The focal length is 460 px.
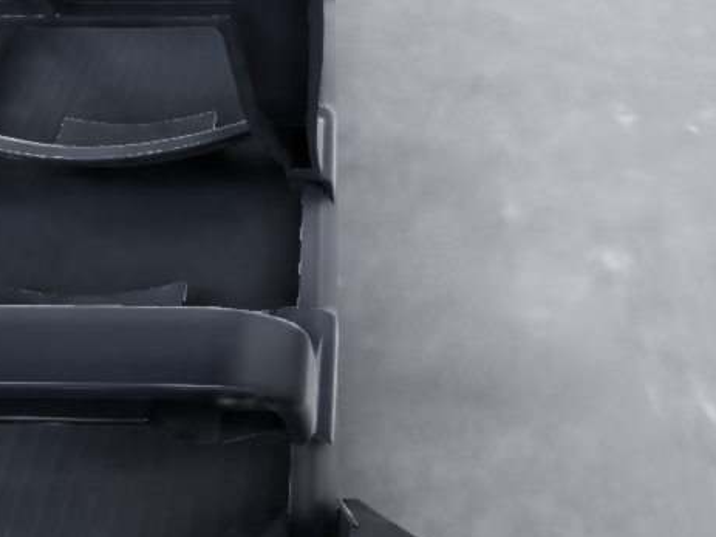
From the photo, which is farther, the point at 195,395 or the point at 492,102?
the point at 492,102

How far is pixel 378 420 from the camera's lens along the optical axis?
144 millimetres

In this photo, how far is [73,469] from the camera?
81 millimetres

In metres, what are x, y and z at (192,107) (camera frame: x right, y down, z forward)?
(-0.047, -0.046, 0.127)

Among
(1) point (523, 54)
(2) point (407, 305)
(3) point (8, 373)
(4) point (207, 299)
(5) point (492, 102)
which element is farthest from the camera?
(1) point (523, 54)

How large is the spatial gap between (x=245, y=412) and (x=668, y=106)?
251 mm

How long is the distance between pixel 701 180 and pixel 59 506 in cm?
24.5

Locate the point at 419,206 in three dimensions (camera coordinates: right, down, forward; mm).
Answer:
(25, -26, 188)

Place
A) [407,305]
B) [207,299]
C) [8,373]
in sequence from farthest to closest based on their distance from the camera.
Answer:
[407,305] > [207,299] > [8,373]

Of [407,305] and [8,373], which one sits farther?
[407,305]

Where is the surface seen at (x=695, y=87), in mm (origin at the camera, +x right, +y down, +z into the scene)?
(165, -90, 233)

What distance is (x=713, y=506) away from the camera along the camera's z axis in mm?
136

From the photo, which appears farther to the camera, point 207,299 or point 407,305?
point 407,305

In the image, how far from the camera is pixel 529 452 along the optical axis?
5.56 inches

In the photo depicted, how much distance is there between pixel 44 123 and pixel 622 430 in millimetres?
192

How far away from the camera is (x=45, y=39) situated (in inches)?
5.48

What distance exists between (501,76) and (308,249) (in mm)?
188

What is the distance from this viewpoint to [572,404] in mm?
149

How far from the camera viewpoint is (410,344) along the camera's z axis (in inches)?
6.20

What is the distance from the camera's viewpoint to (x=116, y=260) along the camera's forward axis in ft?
0.333

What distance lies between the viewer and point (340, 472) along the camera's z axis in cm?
13.6

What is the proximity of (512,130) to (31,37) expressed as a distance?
0.190 metres

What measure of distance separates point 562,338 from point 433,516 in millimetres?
73
